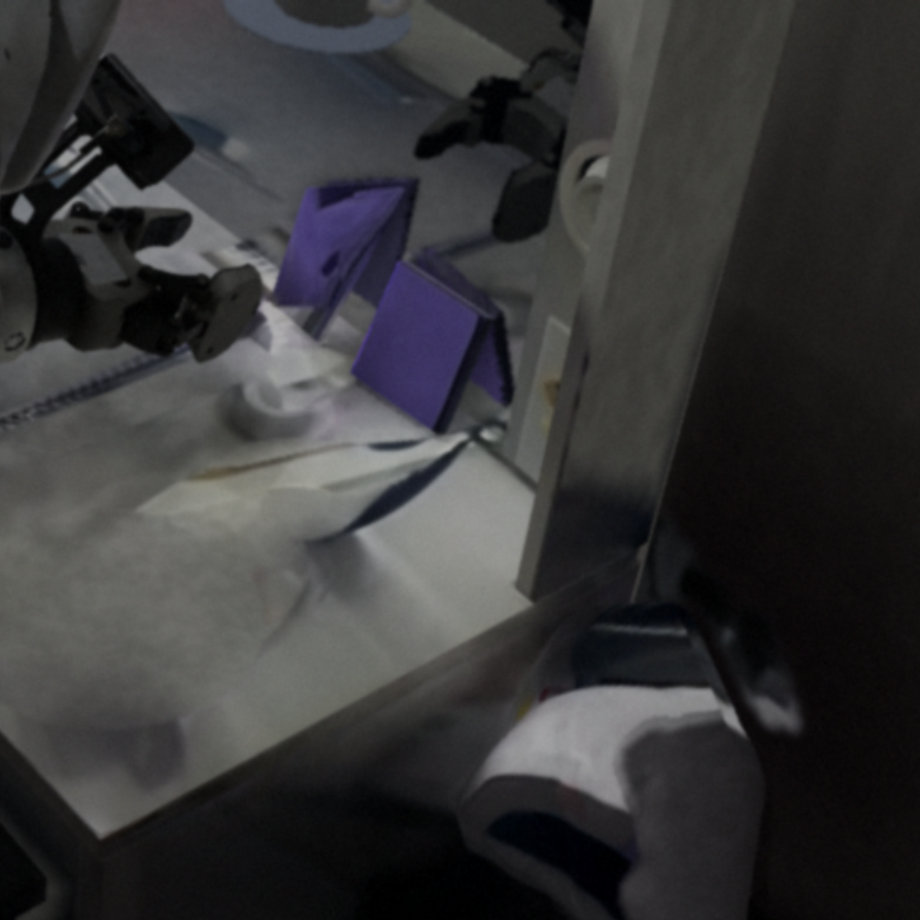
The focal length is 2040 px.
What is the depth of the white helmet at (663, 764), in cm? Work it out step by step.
Actual size ≈ 15.6 cm
Opposite edges: (571, 918), (718, 674)
Apparent size = √((718 - 571)² + (918 - 674)²) = 285 px
Distance from the camera = focal length · actual size / apparent size = 2040 · 15.6 / 285 = 111.7 cm
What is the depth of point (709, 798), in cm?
107.7
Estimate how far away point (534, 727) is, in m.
1.108
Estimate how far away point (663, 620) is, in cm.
112.0
